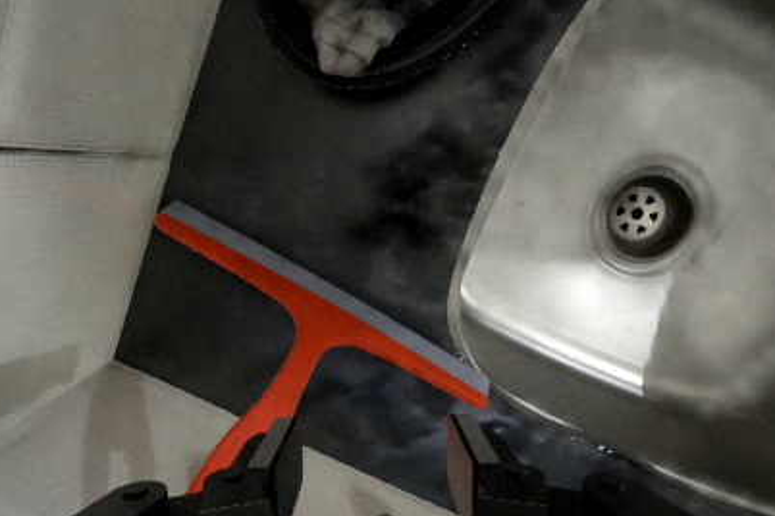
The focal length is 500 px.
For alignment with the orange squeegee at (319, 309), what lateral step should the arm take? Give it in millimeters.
34 mm left
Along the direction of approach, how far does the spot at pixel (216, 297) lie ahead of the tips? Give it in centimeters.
roughly 20.3 cm
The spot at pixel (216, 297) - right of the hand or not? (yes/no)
no
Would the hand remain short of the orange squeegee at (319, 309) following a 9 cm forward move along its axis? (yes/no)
yes
